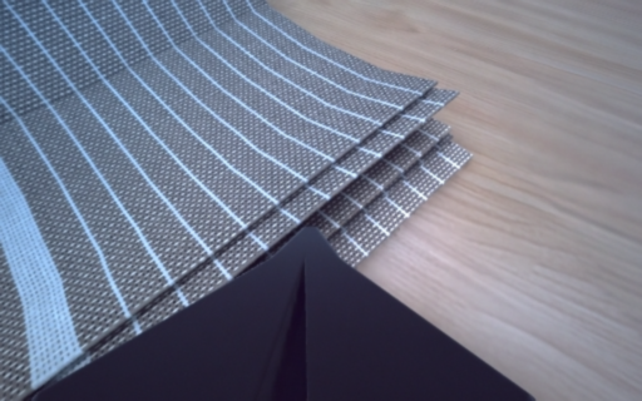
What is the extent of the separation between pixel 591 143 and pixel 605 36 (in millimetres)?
107

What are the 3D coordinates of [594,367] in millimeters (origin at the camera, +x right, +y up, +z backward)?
(92, -56, -106)

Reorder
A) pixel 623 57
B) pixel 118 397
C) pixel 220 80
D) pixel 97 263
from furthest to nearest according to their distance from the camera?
pixel 623 57
pixel 220 80
pixel 97 263
pixel 118 397

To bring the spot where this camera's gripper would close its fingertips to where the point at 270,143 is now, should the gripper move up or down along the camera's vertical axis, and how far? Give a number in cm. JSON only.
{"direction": "up", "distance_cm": 3.7}

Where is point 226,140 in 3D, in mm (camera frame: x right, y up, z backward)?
(-39, 24, -128)

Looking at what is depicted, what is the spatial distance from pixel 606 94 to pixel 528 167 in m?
0.081

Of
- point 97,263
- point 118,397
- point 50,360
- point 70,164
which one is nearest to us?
point 118,397

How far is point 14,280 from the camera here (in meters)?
0.097

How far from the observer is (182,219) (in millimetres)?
104

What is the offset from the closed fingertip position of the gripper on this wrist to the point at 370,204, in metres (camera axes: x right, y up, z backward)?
(0.024, 0.012, -0.032)

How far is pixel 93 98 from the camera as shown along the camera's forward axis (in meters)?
0.144

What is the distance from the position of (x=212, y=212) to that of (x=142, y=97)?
0.081m

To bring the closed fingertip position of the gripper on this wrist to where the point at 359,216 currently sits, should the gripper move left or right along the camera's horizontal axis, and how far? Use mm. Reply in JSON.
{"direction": "right", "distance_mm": 19}

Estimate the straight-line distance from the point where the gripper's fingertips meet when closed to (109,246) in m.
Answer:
0.065

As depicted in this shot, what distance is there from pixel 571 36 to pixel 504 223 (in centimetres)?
16.4

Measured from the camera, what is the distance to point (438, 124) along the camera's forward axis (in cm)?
14.7

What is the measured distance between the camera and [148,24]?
15.8 cm

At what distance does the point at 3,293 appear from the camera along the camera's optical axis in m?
0.095

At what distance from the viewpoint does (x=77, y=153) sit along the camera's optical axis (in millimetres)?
128

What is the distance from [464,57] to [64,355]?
23.2 centimetres

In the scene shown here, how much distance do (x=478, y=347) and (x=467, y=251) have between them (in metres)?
0.036

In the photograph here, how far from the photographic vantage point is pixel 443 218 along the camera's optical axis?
136mm

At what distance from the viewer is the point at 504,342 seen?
110mm

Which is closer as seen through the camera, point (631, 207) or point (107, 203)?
point (107, 203)

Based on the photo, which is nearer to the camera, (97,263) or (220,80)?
(97,263)

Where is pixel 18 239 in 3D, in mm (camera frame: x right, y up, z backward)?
(-102, -13, -106)
